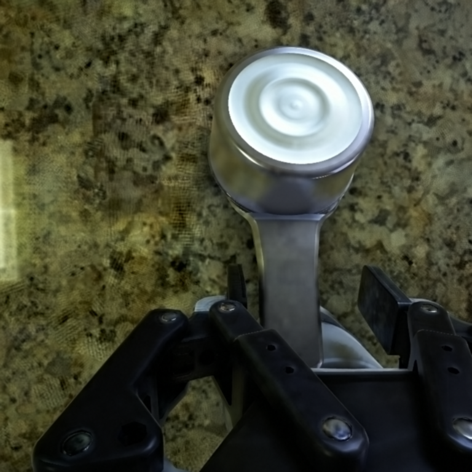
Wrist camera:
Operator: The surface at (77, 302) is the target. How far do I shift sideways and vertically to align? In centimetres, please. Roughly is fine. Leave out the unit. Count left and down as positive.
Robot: 11, 2
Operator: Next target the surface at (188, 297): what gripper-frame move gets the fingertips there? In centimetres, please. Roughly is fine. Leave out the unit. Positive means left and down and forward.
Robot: 5, 2, 2
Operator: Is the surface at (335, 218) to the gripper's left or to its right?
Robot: right
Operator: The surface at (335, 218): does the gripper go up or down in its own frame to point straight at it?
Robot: up
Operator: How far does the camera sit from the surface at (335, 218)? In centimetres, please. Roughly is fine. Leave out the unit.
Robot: 20
